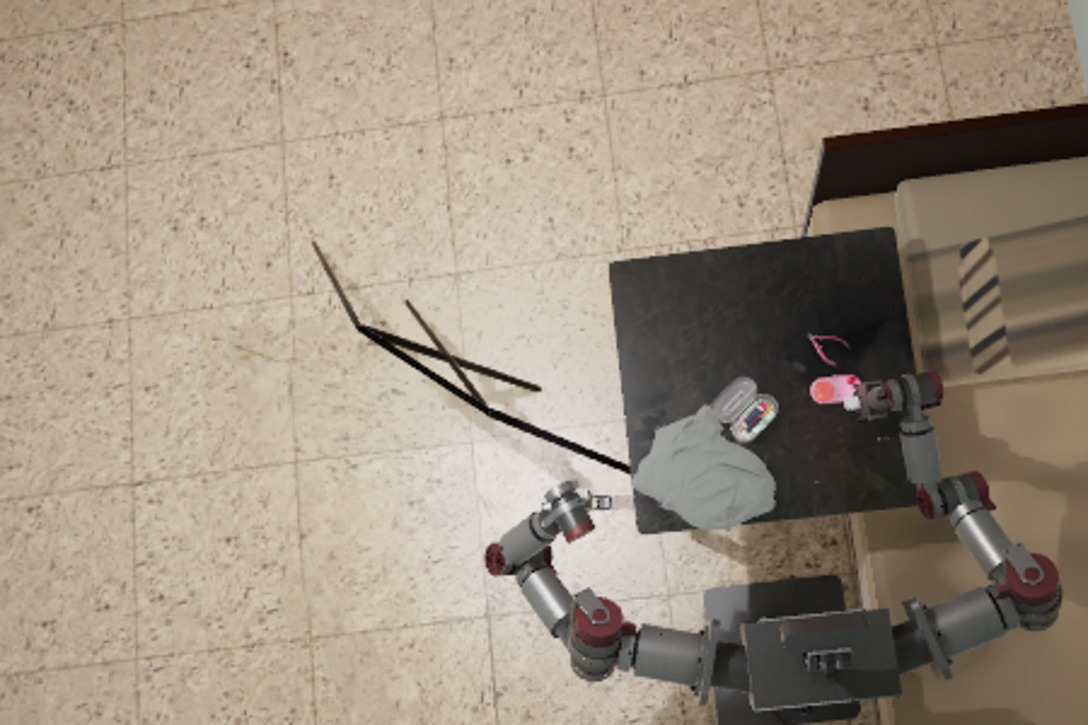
The striped pillow is at a depth of 2.94 metres.
In reality, the grey fabric garment is 0.30 metres wide.
The estimated distance from the grey fabric garment at <683, 453> to the clear plastic box at <745, 392> is 0.21 metres.
